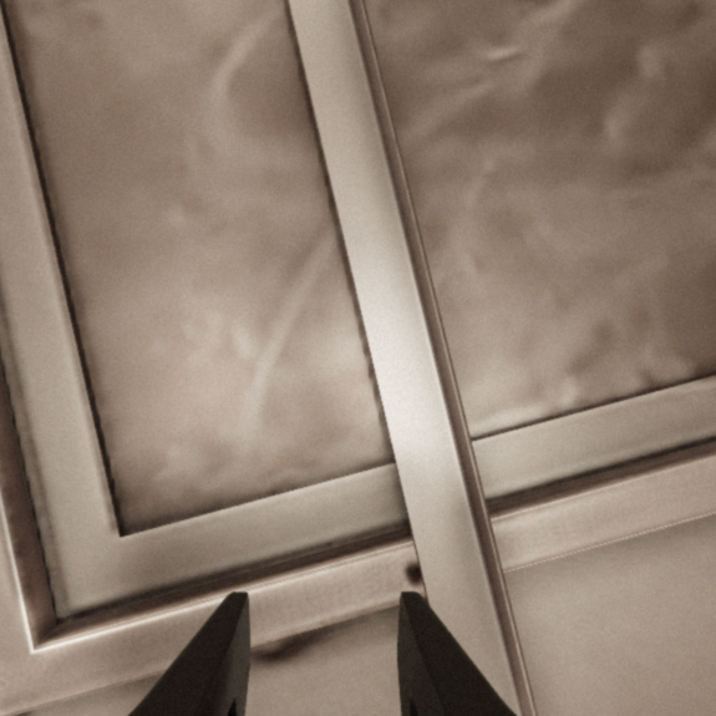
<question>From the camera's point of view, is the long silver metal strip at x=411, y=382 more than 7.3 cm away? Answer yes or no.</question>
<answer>Yes</answer>
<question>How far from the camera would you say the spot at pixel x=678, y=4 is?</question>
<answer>20 cm</answer>
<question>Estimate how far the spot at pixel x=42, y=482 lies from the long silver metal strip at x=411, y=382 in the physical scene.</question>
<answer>11 cm</answer>
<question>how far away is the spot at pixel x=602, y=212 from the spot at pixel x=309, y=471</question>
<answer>13 cm</answer>
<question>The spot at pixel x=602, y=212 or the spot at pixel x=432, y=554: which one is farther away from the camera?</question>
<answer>The spot at pixel x=602, y=212</answer>
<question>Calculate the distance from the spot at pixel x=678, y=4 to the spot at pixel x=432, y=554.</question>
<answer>20 cm</answer>
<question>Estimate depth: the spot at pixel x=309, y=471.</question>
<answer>19 cm</answer>
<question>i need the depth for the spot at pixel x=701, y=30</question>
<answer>20 cm</answer>
